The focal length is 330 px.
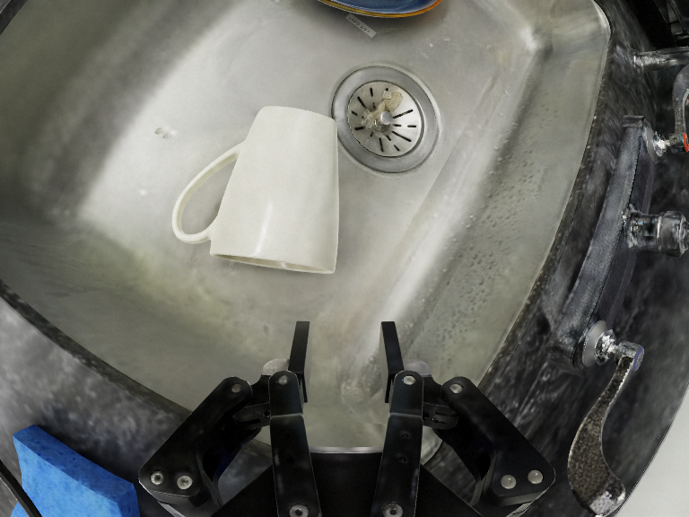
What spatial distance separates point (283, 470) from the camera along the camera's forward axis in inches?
3.17

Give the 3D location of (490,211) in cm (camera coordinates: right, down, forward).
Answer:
(14.0, -4.5, 28.9)

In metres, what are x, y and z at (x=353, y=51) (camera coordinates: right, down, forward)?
(0.009, -0.209, 0.284)

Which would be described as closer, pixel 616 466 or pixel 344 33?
pixel 616 466

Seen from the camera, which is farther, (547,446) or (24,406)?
(547,446)

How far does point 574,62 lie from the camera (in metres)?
0.266

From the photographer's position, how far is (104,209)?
23.0 centimetres

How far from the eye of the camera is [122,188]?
234 mm

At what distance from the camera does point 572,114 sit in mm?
241

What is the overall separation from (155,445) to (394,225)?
0.876 ft

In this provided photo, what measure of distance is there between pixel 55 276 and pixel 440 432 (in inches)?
9.51

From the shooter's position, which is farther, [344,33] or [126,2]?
[344,33]

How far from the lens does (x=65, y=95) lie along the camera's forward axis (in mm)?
187

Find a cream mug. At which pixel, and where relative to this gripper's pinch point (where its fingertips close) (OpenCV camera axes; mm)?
[292,179], offset (-33, -89, 31)

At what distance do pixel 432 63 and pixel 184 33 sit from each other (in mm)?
262

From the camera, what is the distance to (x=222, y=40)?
24.4cm

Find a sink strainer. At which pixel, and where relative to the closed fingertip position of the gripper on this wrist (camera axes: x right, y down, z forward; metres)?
(386, 114), offset (0.042, -0.186, 0.140)

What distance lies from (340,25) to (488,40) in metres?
0.199

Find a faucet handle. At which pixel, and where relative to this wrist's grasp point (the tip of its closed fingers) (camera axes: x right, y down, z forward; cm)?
[586,460], offset (14.5, 8.1, -3.6)

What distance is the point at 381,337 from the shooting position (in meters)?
0.156
